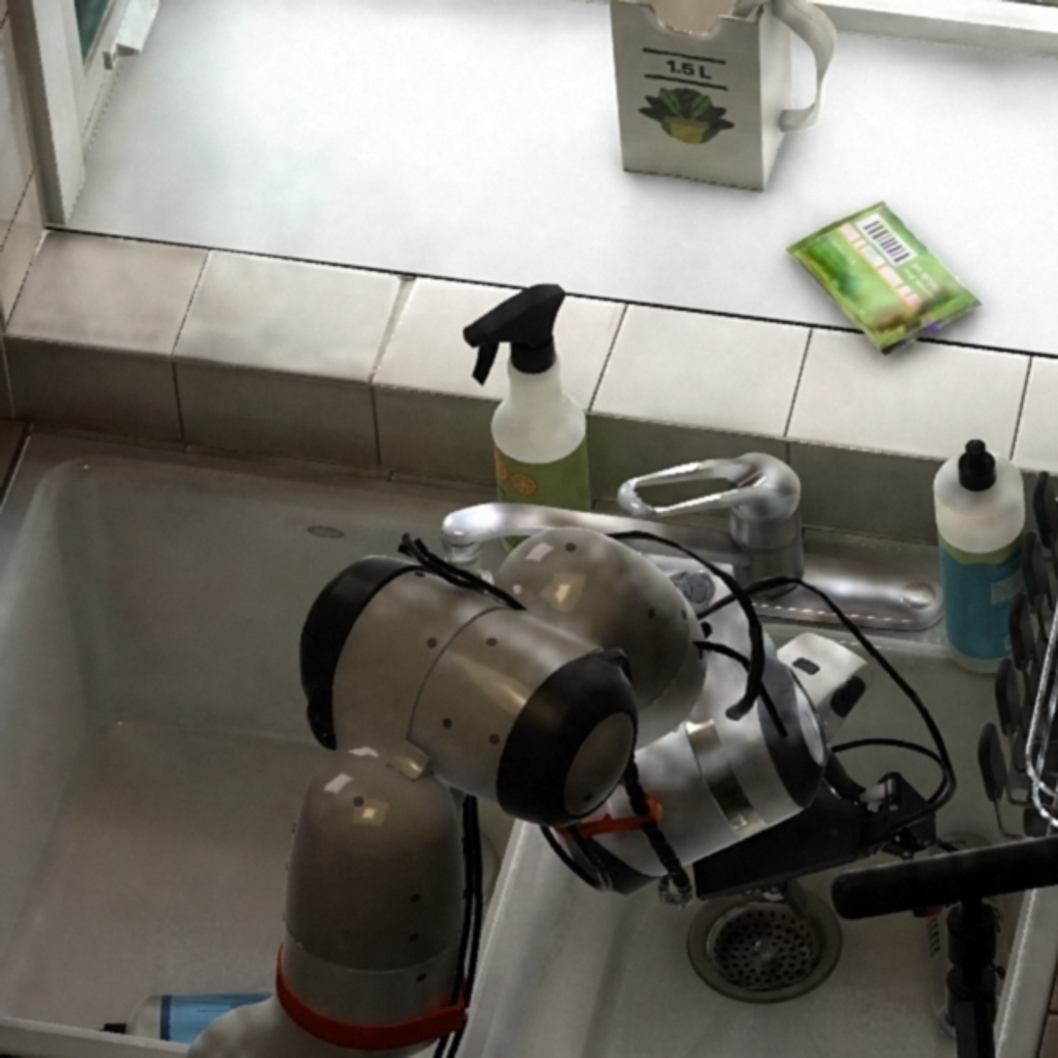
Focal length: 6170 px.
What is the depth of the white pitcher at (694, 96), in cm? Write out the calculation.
Real span ≈ 15.3 cm
Opposite edges: (617, 96), (824, 96)
Apparent span = 824 − 617 = 207 px
Distance = focal length × real span ÷ apparent span = 6170 × 15.3 ÷ 207 = 456.0 cm
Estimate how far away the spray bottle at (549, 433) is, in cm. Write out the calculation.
Real span ≈ 6.5 cm
Opposite edges: (492, 437), (585, 431)
Apparent span = √((585 − 492)² + (437 − 431)²) = 93 px
Distance = focal length × real span ÷ apparent span = 6170 × 6.5 ÷ 93 = 431.2 cm
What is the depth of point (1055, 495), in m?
4.394
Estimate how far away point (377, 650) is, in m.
3.697
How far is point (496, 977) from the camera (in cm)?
419.3
